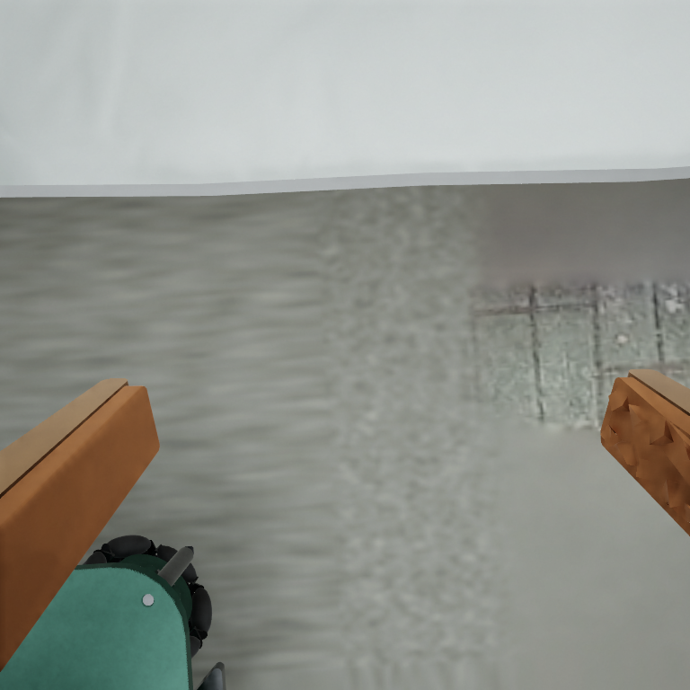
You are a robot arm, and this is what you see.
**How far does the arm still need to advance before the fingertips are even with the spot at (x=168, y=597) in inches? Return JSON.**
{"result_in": 8.5}

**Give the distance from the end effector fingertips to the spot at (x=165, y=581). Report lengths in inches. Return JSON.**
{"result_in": 17.4}

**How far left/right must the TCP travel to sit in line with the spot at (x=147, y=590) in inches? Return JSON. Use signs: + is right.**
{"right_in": -7.8}

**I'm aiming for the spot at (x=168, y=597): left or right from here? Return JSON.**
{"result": "left"}

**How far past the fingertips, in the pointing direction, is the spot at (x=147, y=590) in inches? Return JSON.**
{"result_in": 8.6}

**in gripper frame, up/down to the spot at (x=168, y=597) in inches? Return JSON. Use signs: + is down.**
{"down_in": 13.3}

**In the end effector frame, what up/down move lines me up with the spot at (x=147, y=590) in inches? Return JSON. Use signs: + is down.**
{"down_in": 13.1}

